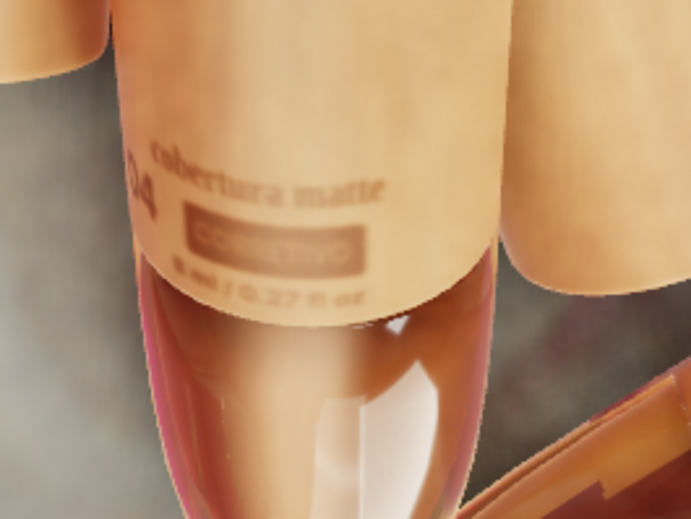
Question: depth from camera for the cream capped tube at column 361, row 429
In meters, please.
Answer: approximately 0.146 m

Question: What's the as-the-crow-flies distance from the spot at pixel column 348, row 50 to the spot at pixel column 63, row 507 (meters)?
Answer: approximately 0.067 m

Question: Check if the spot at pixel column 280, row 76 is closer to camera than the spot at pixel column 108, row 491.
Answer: yes

